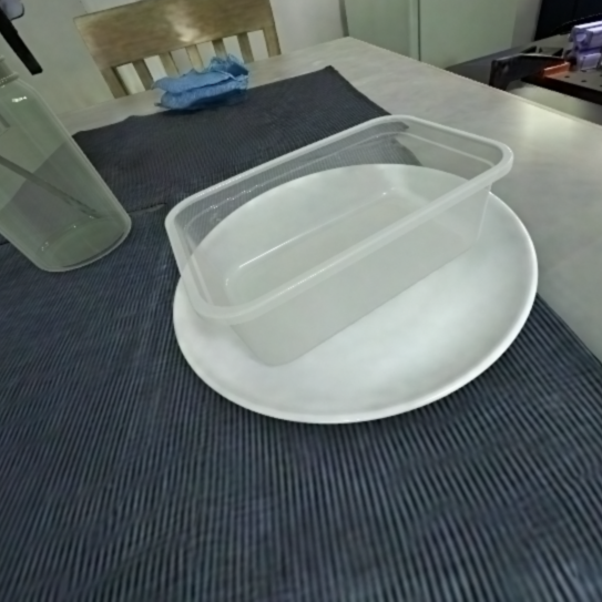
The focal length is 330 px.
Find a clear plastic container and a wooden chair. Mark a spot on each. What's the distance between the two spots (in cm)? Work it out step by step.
Clear plastic container: at (384, 180), depth ≈ 22.8 cm
Wooden chair: at (224, 4), depth ≈ 77.3 cm
Difference in the image plane ≈ 65.2 cm
Depth difference = 77.3 - 22.8 = 54.5 cm
Straight-line distance = √(difference in the image plane² + depth difference²) = √(65.2² + 54.5²) = 85.0 cm
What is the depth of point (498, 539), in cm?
11.0
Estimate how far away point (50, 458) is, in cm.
15.5
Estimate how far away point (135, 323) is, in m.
0.21
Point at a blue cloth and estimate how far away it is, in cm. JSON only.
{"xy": [226, 91], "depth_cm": 48.3}
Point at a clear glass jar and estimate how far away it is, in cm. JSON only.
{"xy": [2, 146], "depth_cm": 20.2}
